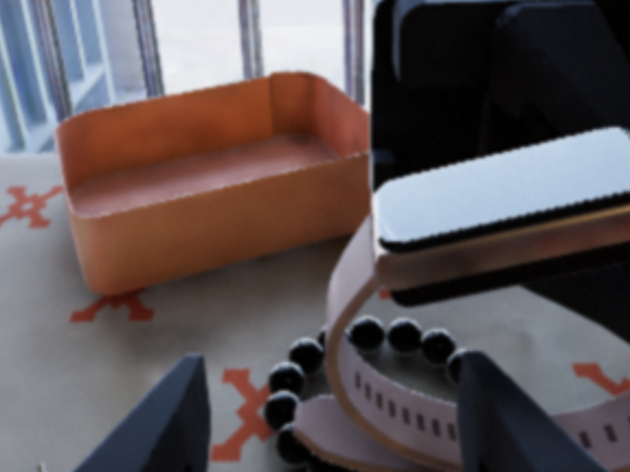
[request] Closer to the jaws, the orange-pink tray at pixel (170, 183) or is it the spot at pixel (521, 172)?
[reply] spot at pixel (521, 172)
[request] Which direction, left or right, aligns the end effector with the spot at pixel (411, 207)?
[reply] right
[request] Measure how far the spot at pixel (411, 207) sits above or below the gripper's centerline in the wrist view. Measure in centimeters.
[reply] 2.5 up
